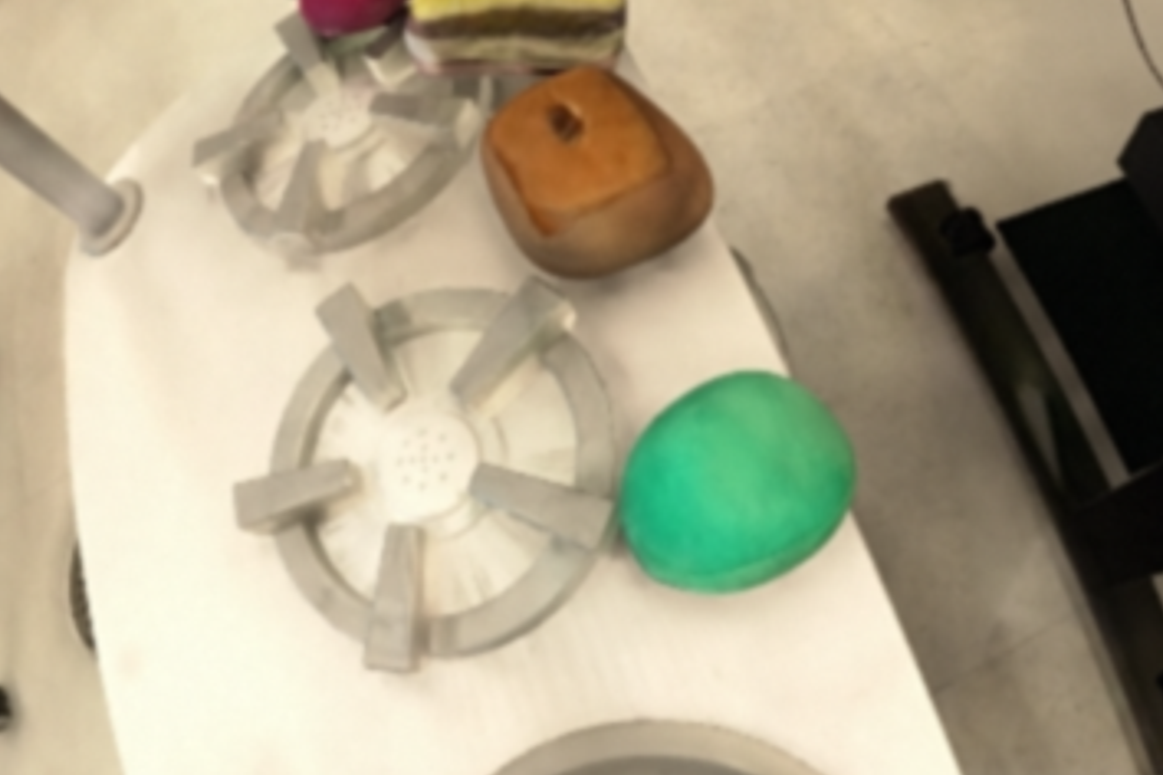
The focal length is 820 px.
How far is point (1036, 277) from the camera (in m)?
0.698
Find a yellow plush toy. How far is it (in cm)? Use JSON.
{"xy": [474, 34], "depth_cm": 27.0}
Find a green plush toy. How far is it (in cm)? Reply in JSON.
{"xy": [704, 487], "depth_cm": 20.6}
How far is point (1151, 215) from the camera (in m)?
0.694
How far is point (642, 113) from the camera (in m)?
0.242
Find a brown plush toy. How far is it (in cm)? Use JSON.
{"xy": [586, 136], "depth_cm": 23.5}
